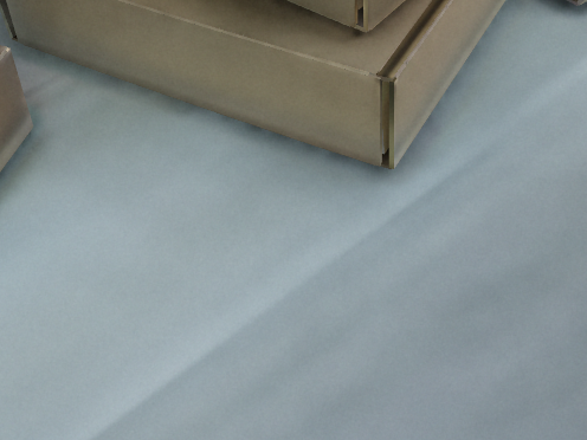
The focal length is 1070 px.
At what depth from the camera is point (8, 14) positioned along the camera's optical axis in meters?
0.38

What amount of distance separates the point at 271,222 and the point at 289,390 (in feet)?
0.19

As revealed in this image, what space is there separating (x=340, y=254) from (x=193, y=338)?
0.160 ft

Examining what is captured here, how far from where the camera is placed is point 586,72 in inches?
14.00

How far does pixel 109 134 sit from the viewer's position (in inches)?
13.68

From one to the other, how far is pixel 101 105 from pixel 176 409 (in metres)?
0.12

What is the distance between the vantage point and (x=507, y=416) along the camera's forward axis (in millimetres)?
272

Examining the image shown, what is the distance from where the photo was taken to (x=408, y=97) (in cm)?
31.8

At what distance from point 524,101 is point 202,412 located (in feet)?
0.49

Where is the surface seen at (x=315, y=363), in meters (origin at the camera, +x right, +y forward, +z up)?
(0.006, 0.285, -0.038)

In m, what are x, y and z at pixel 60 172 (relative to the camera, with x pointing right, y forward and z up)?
(-0.073, 0.337, 0.015)

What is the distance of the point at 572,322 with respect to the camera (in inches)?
11.40

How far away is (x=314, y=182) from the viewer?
0.33 m

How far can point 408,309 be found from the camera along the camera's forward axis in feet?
0.97

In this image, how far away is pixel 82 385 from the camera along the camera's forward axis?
0.28 m

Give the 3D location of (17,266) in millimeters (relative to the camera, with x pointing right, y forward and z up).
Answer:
(-80, 312, -13)
